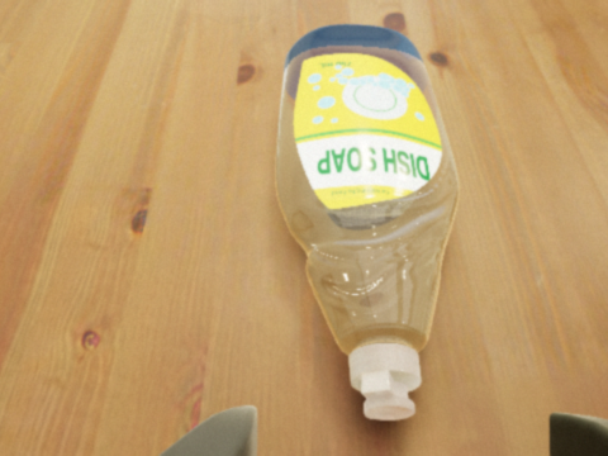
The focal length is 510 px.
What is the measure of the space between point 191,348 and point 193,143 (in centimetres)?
15.1

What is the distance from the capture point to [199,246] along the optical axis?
0.29m

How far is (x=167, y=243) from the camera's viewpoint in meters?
0.29

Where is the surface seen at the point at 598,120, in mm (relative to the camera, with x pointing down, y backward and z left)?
(-74, -369, -203)

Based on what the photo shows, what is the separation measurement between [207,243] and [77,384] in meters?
0.10

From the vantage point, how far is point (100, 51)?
410mm

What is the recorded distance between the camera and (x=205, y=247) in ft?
0.96

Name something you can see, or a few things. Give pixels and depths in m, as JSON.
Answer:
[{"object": "dish soap bottle", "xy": [360, 112], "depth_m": 0.288}]

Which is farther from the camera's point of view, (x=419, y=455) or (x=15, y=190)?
(x=15, y=190)

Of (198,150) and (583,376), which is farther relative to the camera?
(198,150)

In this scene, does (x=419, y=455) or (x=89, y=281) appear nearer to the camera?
(x=419, y=455)

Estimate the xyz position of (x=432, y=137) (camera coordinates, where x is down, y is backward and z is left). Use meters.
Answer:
(-0.051, -0.293, -0.072)

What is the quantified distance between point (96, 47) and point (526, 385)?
1.290 ft

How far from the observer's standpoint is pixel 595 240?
1.002 ft

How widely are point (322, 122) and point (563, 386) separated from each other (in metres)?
0.18

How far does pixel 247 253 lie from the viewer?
0.29 meters

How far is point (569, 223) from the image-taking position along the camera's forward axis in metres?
0.31

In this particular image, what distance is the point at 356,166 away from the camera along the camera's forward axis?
0.872ft
